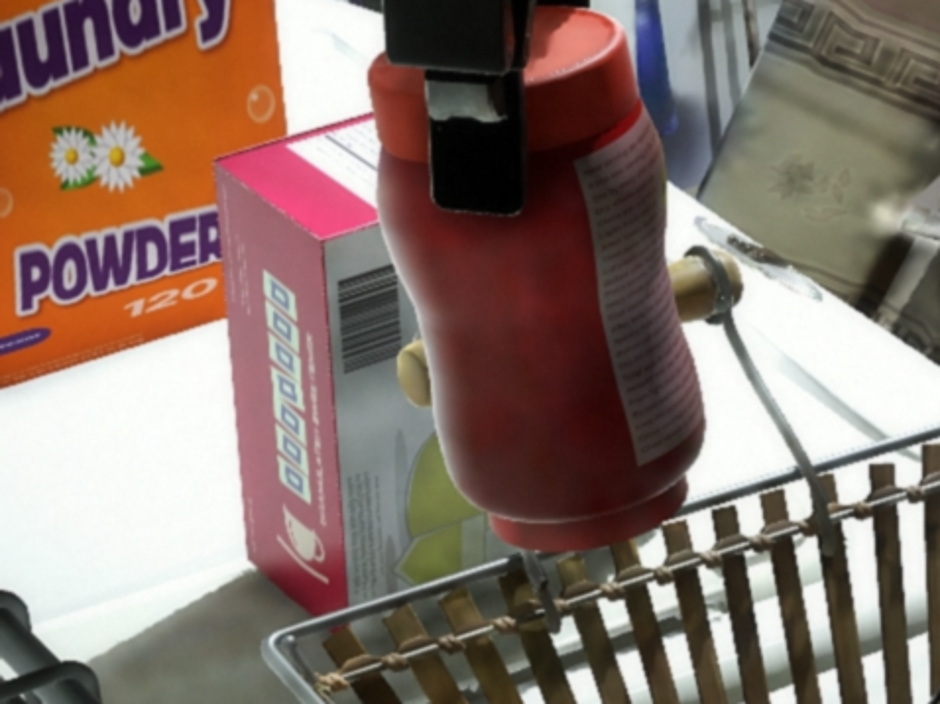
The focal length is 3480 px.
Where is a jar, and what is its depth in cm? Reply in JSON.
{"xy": [594, 388], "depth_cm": 82.7}
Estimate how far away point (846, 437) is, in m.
1.220
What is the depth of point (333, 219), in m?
1.021
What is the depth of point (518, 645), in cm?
108.1
